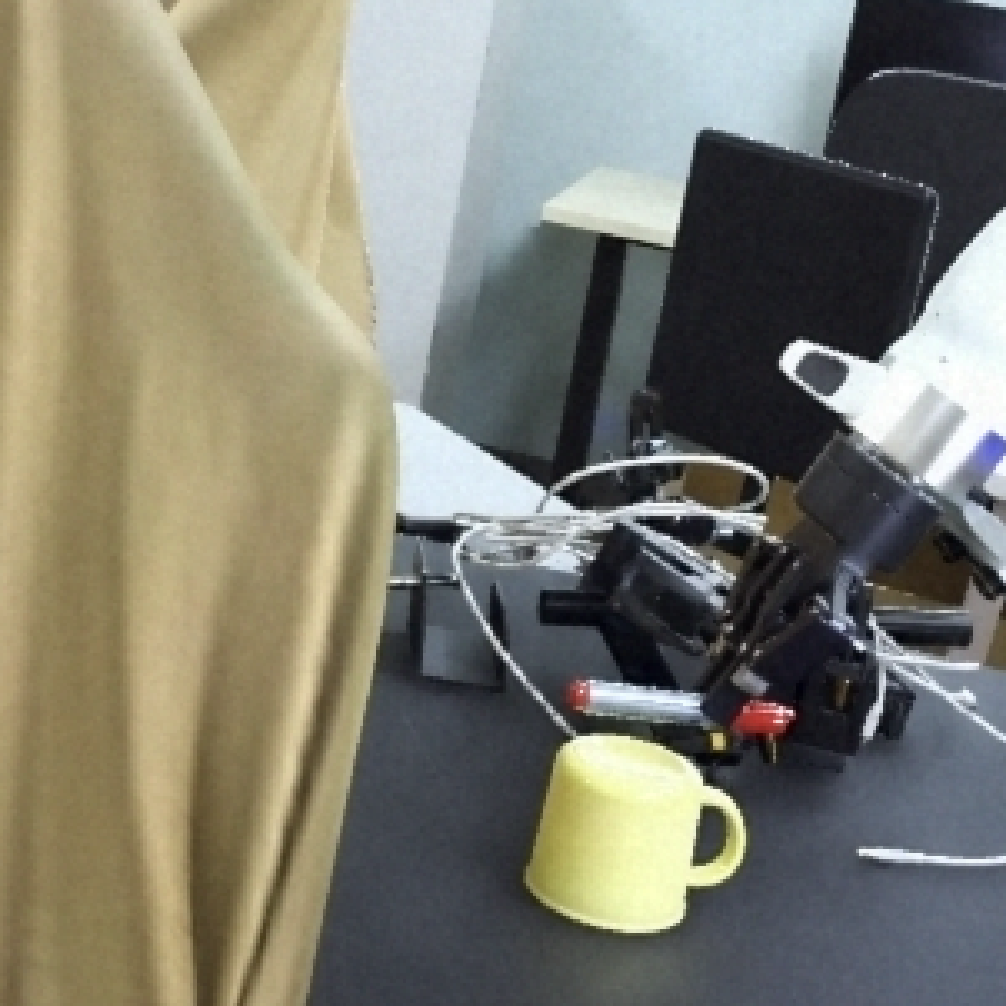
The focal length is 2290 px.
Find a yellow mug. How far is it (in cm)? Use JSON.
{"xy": [587, 841], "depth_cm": 129.8}
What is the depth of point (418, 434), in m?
3.004
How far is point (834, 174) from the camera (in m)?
2.990
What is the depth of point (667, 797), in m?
1.295
